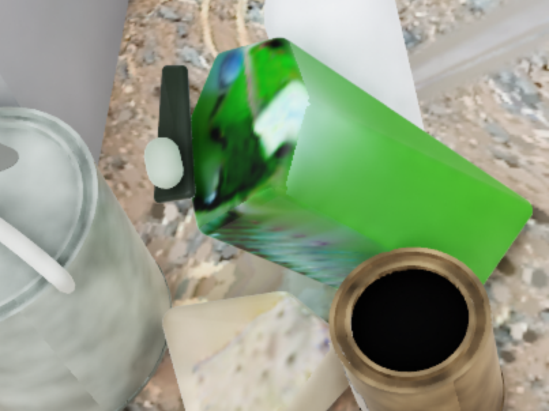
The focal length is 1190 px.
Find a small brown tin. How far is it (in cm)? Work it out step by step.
Position in the image: (412, 340)
Endpoints: (341, 363), (494, 335)
Size in the image = sqrt((494 - 341)^2 + (363 - 335)^2) = 156 px
Physical size: about 9.2 cm
Depth = focal length * physical size / size in the image = 1190 * 9.2 / 156 = 70.2 cm
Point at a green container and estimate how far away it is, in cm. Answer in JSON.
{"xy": [286, 200], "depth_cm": 69.0}
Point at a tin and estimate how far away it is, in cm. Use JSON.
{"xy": [15, 298], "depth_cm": 73.6}
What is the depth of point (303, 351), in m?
0.777
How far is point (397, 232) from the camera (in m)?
0.755
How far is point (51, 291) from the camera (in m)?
0.736
